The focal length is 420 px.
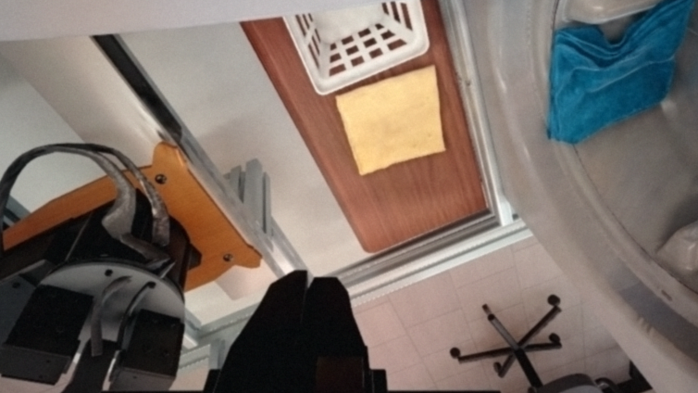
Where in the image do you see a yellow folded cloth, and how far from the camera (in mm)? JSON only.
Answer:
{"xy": [385, 140], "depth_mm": 456}

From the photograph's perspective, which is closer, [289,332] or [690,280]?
[289,332]

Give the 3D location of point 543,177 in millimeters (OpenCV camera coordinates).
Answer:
(172, -17, 372)

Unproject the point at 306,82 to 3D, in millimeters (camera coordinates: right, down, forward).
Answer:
(-42, -112, 413)

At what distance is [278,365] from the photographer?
0.097 m

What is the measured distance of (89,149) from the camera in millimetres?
278

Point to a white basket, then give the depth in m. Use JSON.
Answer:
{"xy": [330, 26], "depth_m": 0.384}

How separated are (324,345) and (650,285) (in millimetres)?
304

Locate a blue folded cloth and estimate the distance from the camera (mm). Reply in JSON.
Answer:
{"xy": [579, 99], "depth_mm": 338}

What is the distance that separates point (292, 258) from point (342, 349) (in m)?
0.414

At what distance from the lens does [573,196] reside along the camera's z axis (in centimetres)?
36.5

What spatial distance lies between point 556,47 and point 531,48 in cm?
2.9

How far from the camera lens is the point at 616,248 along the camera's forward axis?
336mm

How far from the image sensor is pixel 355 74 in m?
0.358

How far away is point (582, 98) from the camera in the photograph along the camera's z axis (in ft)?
1.117

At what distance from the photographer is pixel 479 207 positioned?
549 mm

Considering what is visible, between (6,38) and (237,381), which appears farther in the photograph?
(237,381)

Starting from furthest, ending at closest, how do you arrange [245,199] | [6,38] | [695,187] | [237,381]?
[245,199] → [695,187] → [237,381] → [6,38]

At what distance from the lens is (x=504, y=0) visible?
0.299m

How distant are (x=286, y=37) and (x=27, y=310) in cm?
28.7
